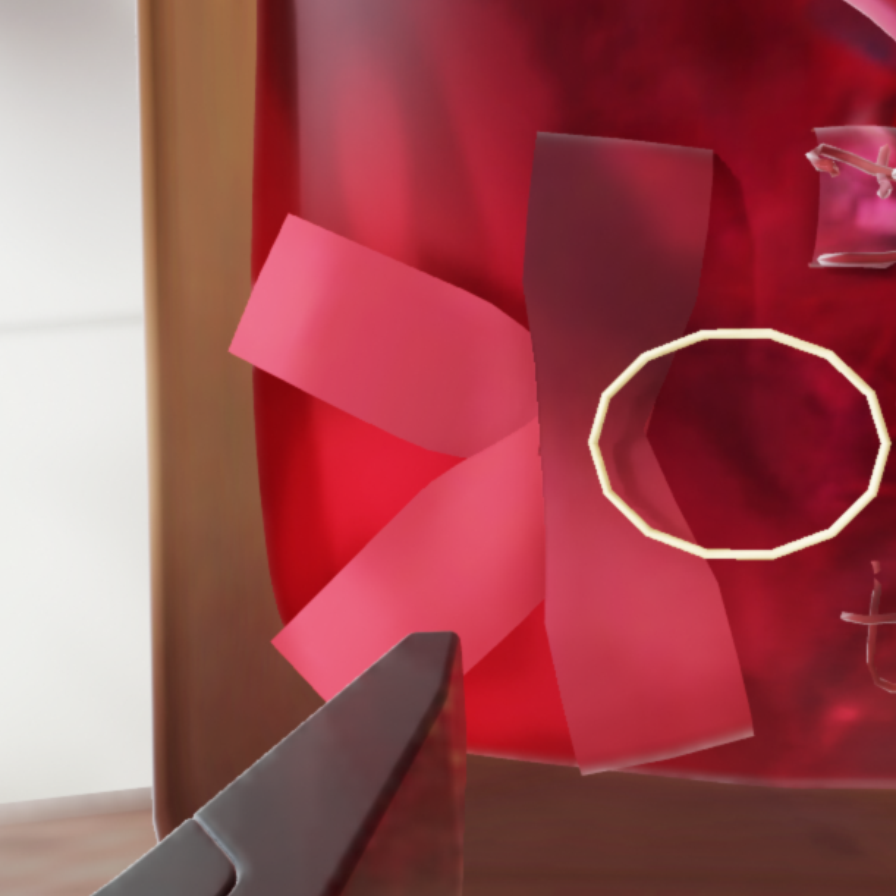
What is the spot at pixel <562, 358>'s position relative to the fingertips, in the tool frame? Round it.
Left: 0 inches, up: 1 inch and forward: 1 inch.

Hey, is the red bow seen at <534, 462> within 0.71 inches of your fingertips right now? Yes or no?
No.

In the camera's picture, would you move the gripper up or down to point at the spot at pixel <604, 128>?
Up.

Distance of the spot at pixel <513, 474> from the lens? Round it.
About 5 inches.

